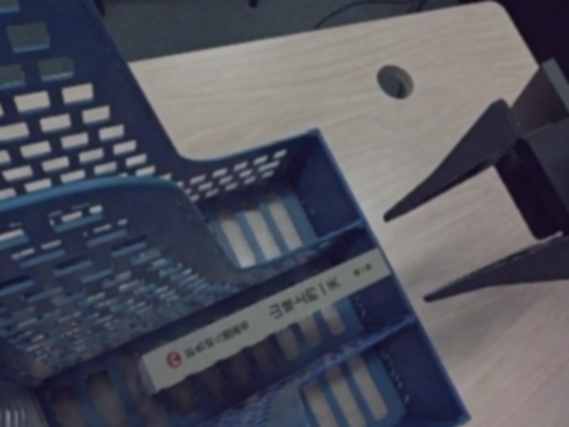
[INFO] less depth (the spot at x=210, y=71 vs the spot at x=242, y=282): The spot at x=242, y=282.
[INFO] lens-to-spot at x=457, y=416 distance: 31.9 cm.
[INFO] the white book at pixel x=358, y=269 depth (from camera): 22.7 cm.
